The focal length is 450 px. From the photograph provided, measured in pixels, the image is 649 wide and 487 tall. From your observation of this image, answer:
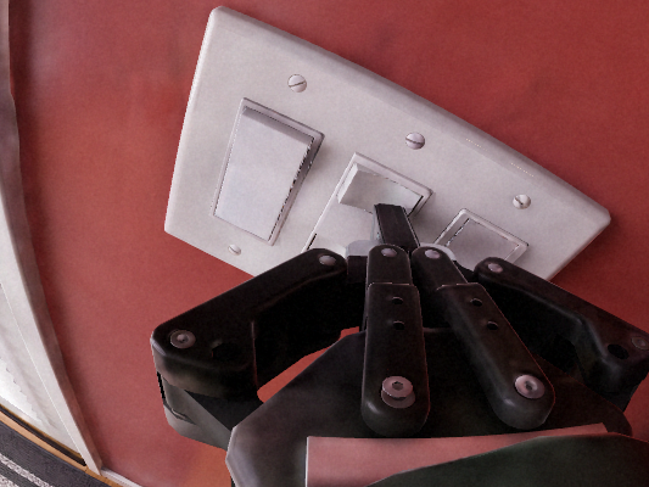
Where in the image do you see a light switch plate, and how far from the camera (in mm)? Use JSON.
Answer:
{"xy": [357, 102], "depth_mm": 146}

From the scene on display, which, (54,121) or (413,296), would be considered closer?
(413,296)

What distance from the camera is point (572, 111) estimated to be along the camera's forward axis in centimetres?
13.3

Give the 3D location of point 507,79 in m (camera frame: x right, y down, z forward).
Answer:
(0.061, -0.054, 0.133)

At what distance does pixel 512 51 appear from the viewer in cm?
12.6

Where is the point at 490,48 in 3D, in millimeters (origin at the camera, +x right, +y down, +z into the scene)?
(54, -62, 128)

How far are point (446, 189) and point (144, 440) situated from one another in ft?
1.973

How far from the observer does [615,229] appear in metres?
0.158

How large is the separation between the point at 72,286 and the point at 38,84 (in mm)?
180

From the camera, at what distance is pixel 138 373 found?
1.273ft

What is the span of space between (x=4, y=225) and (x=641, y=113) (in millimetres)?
356

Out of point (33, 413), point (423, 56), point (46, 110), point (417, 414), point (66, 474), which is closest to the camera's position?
point (417, 414)

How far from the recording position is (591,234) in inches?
6.10

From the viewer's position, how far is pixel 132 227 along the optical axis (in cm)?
23.8

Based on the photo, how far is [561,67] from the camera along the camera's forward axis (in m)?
0.124

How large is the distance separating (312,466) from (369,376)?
20mm

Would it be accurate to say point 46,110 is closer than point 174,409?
No

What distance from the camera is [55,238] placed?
0.896 feet
